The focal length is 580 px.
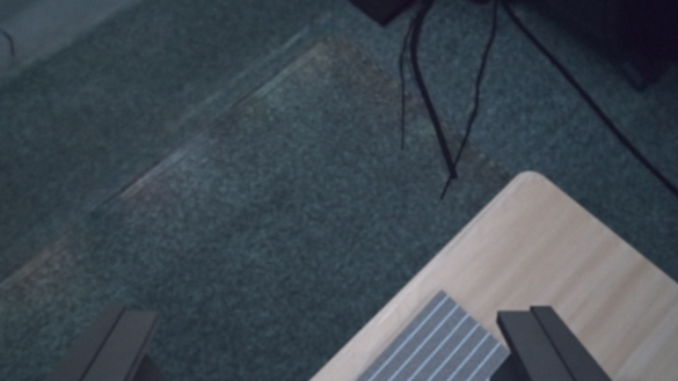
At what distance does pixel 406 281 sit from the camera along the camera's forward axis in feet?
4.14

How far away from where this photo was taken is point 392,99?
1465 millimetres

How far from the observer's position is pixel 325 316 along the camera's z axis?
122.3 cm

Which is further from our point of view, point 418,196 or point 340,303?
point 418,196

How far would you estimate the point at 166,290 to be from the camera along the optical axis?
4.057 feet

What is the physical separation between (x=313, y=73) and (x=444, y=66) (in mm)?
339

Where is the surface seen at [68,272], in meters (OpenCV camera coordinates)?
(-0.584, 0.178, 1.246)

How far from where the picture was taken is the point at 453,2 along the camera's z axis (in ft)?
5.27

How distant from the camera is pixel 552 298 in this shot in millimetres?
567

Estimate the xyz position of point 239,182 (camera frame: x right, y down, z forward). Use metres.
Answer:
(-0.232, -0.019, 1.352)

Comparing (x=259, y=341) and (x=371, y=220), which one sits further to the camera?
(x=371, y=220)

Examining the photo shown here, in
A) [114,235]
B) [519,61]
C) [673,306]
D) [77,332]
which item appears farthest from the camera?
[519,61]

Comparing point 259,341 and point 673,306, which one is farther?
point 259,341

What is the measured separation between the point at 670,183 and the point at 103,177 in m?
1.32

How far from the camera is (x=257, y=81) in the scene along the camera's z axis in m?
1.48

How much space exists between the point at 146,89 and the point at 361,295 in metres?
0.74

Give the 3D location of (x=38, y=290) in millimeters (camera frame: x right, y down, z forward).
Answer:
(-640, 212, 1228)

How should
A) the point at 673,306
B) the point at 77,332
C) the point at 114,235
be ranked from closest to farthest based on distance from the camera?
the point at 673,306, the point at 77,332, the point at 114,235

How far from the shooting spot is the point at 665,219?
1344mm

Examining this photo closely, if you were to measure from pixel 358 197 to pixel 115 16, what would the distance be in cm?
83.1

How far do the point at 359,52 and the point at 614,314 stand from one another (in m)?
1.10

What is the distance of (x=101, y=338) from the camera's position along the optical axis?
0.384 ft

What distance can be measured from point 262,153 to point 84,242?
446mm
